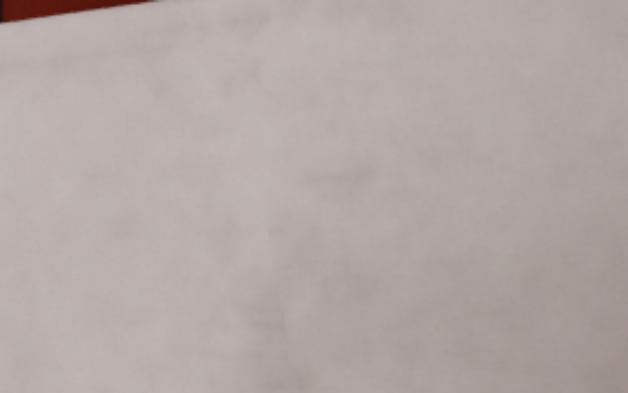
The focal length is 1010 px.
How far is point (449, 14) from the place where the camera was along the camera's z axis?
0.16 metres

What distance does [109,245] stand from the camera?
0.20m

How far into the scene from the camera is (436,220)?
16.6 centimetres

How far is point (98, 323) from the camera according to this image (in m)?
0.20

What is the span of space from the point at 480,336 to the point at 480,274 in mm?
11

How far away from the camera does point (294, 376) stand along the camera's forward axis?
18.7cm

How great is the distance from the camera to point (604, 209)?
0.509ft

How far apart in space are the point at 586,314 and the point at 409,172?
3.7 cm

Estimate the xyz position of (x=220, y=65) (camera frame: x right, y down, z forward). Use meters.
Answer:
(-0.016, -0.023, 0.176)

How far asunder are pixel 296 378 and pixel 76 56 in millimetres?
74

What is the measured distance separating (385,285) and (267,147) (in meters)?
0.03

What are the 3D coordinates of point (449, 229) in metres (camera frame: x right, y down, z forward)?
(0.022, 0.006, 0.165)

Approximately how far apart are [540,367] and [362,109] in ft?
0.17

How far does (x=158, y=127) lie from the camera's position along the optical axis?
18.4 centimetres

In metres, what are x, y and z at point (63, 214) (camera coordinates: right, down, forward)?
(-0.049, 0.004, 0.198)

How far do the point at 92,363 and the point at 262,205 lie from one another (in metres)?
0.06

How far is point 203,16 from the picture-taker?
0.582ft

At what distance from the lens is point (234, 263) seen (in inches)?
7.33
